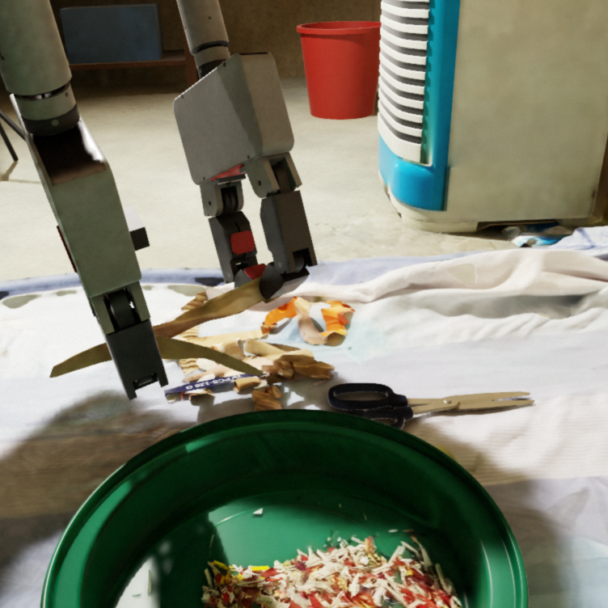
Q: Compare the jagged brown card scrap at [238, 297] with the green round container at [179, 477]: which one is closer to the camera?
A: the green round container
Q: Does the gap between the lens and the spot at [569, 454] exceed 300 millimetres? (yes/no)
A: yes
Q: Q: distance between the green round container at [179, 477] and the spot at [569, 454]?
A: about 406 millimetres
